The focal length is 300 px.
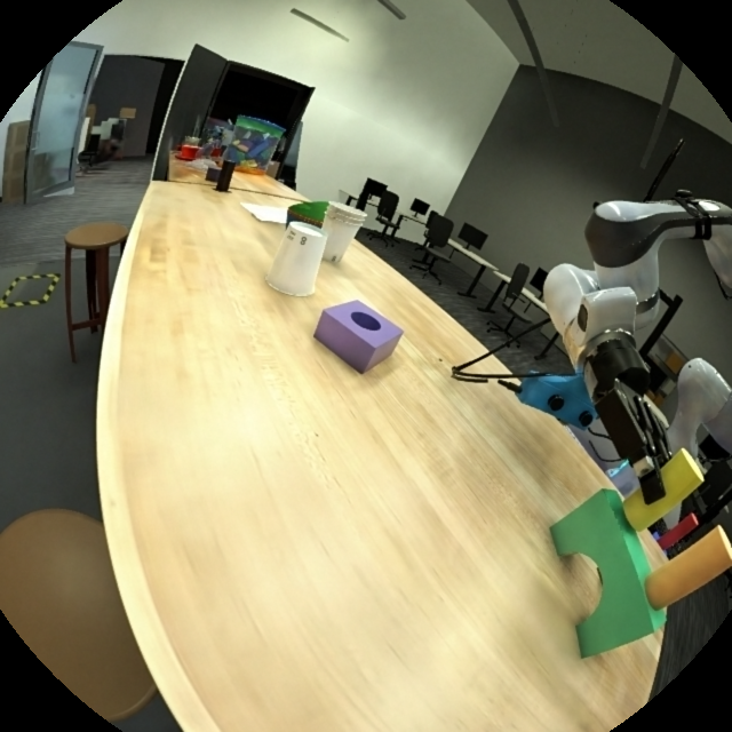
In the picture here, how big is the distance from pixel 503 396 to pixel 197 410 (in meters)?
0.411

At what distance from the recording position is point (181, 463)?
0.168 m

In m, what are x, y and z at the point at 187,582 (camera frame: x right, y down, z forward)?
(-0.097, 0.118, 0.114)

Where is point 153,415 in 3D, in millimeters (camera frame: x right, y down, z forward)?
(-156, 37, 183)

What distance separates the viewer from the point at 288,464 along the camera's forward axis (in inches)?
8.14

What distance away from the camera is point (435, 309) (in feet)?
2.006

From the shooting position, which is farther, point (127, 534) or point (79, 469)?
point (79, 469)

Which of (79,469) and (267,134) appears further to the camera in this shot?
(267,134)

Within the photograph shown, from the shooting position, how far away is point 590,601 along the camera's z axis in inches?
7.05

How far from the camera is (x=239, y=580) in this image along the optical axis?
129 mm

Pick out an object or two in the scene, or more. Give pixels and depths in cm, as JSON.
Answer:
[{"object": "purple block", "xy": [367, 334], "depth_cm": 32.3}, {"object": "green block", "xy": [614, 535], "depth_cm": 17.1}, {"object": "yellow cylinder", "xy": [676, 477], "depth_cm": 13.9}, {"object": "red cylinder", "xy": [659, 541], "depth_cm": 38.0}]

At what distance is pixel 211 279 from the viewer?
35.7cm

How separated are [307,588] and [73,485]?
1.299 metres

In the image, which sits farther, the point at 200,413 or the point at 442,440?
the point at 442,440

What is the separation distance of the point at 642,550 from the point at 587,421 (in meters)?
0.190

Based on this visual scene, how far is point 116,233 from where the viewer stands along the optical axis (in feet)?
3.111

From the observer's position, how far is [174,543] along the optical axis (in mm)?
128

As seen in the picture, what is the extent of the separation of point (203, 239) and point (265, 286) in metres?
0.190
